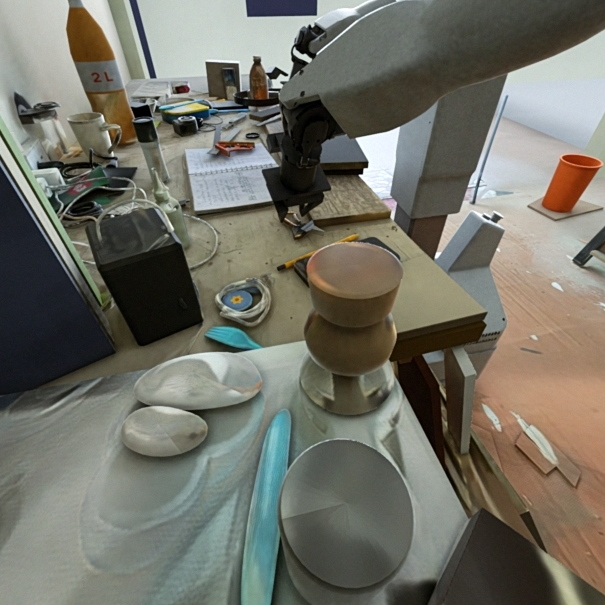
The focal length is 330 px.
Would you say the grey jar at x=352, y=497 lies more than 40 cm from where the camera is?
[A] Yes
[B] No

B

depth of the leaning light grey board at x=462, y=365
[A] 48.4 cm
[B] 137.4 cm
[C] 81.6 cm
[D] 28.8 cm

A

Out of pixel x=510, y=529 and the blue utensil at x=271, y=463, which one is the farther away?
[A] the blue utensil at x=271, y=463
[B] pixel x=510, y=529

A

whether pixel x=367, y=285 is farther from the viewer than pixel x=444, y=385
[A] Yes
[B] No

B

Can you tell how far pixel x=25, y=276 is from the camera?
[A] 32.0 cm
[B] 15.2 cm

A

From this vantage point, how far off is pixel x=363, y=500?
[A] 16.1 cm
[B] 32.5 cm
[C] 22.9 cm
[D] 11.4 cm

A

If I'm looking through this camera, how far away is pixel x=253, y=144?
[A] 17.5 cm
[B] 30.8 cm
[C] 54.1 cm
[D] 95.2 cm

D

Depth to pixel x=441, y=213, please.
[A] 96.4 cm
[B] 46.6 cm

A

